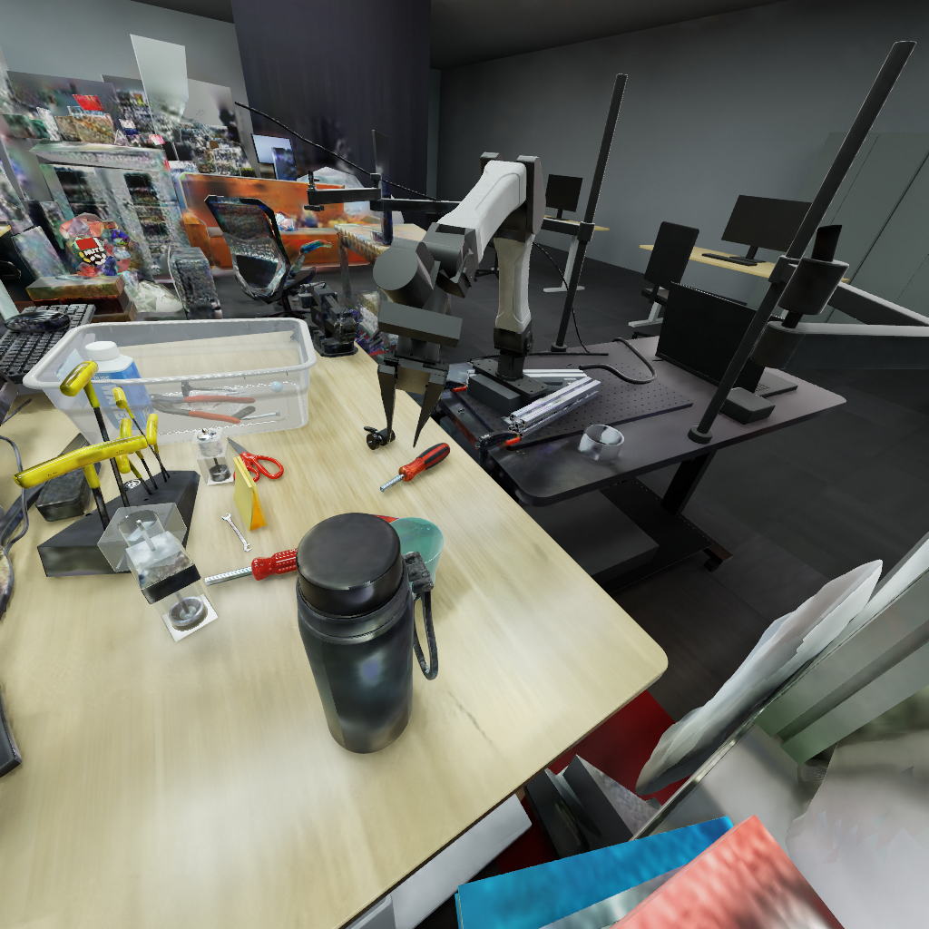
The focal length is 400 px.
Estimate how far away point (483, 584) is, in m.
0.53
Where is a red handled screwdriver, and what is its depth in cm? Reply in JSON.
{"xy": [281, 567], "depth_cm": 50.2}
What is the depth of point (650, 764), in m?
0.62
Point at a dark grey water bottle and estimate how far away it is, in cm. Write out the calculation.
Location: (353, 675)
Opposite edges: (311, 668), (436, 644)
Span in pixels = √((436 - 311)² + (668 - 644)²) = 127 px
Actual span ≈ 9.1 cm
Distance from the camera = focal length × actual span / span in pixels = 400 × 9.1 / 127 = 28.7 cm
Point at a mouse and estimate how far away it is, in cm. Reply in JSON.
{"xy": [24, 321], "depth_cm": 85.2}
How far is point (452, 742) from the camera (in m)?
0.38
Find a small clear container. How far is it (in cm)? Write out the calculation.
Location: (212, 470)
Opposite edges: (204, 428), (220, 483)
Span in pixels = √((220 - 204)² + (483 - 428)²) = 57 px
Actual span ≈ 9.2 cm
Distance from the camera = focal length × actual span / span in pixels = 400 × 9.2 / 57 = 64.6 cm
